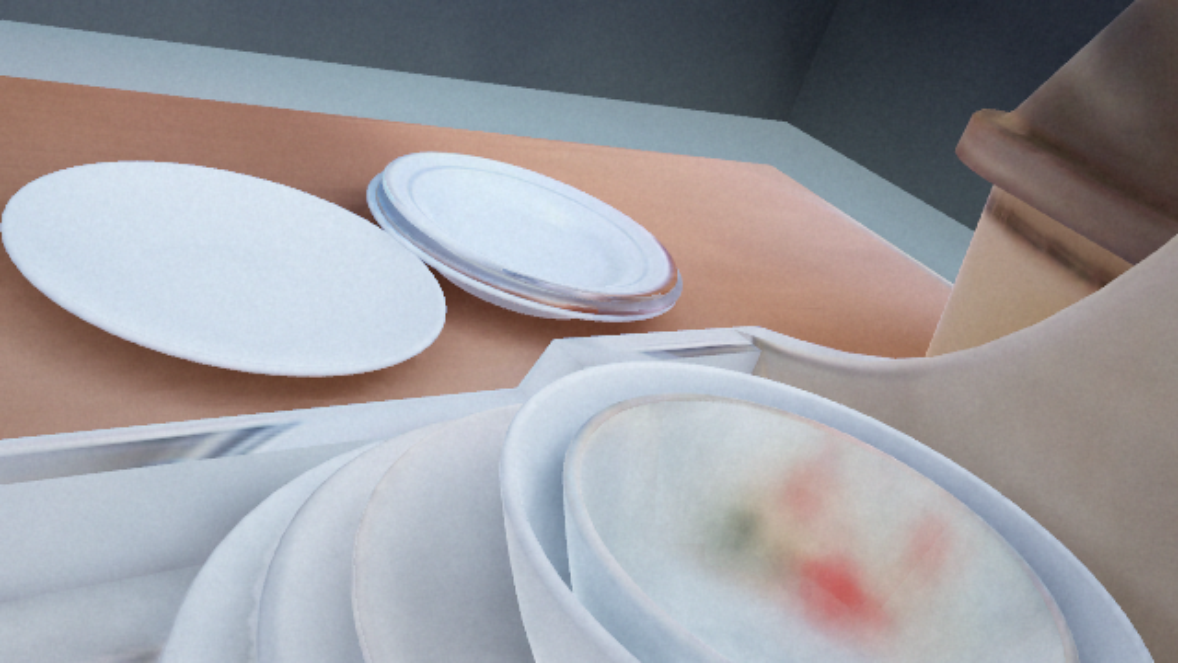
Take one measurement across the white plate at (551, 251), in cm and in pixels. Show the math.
True size ≈ 14.3 cm
Edges: (383, 173), (675, 283)
Size in the image = √((675 - 383)² + (283 - 173)²) = 312 px
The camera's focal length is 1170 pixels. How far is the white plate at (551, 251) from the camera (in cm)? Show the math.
Distance from the camera = focal length × true size / size in the image = 1170 × 14.3 / 312 = 53.6 cm
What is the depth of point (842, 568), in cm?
29.5
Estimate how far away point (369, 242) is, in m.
0.503
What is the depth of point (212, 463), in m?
0.280
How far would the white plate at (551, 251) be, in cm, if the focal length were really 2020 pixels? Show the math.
Distance from the camera = focal length × true size / size in the image = 2020 × 14.3 / 312 = 92.6 cm
